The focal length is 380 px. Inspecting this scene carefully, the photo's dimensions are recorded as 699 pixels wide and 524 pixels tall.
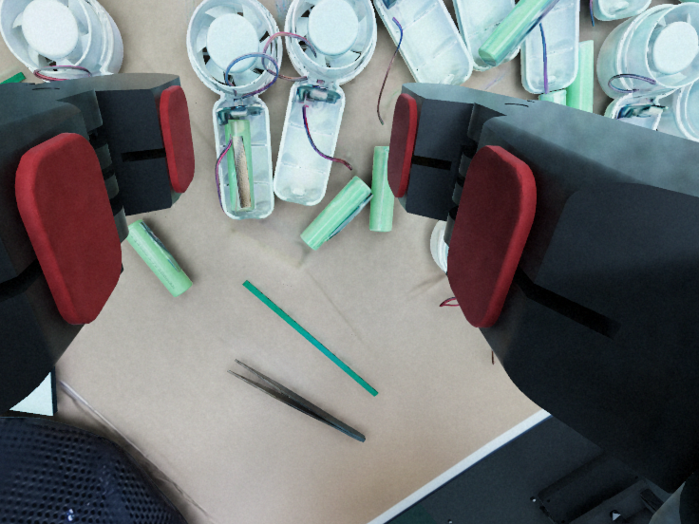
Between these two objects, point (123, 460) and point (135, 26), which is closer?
point (135, 26)

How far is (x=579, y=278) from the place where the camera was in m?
0.060

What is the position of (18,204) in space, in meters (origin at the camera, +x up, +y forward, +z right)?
(0.009, 0.054, -0.051)

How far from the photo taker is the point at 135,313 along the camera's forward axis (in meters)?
0.235

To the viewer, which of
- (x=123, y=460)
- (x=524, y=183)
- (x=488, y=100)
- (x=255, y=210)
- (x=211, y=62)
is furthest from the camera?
(x=123, y=460)

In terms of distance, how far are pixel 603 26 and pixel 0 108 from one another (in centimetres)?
29.2

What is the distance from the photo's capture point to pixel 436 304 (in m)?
0.266

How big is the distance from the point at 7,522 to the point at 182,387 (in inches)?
4.54

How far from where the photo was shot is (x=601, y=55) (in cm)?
23.6

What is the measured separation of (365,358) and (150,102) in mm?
208

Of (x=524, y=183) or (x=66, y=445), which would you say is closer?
(x=524, y=183)

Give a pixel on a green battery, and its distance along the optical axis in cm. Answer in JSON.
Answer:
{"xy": [522, 25], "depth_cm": 20.2}

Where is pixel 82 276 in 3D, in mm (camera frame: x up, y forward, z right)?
(-3, 69, -51)

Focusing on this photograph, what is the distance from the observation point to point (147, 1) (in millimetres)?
195

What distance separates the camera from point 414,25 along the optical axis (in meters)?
0.212

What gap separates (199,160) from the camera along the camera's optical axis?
219 millimetres

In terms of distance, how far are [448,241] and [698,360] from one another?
0.073 metres

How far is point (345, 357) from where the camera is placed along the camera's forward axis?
0.266m
